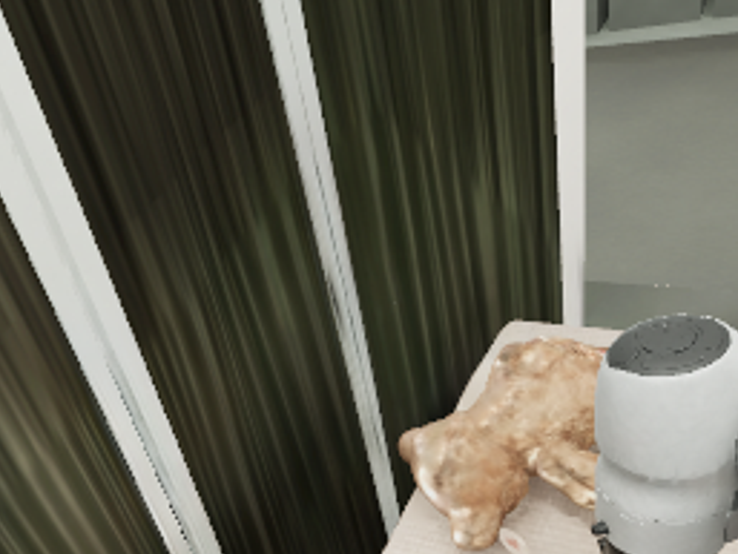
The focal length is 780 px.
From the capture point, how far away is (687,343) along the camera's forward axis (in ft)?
1.923

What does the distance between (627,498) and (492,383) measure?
36.1 centimetres

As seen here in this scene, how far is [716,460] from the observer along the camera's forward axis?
598mm

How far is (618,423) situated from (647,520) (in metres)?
0.085

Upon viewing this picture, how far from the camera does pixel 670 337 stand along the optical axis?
598 mm

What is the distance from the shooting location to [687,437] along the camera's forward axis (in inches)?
22.95

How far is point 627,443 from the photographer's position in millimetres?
601

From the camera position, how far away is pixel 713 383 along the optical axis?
57.0cm

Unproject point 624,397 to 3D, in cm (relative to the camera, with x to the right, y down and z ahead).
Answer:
(16.2, 8.6, 58.8)

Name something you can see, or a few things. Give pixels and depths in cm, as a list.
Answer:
- brown stuffed animal (469,463): 94.3 cm

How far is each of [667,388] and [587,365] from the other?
39.3cm

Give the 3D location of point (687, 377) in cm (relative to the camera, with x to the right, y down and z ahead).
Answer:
(19.1, 6.8, 56.6)

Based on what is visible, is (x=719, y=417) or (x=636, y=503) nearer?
(x=719, y=417)

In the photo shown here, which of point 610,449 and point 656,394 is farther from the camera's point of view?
point 610,449

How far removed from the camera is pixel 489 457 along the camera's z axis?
946mm

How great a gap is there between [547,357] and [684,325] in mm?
370

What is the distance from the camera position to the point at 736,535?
0.652 m
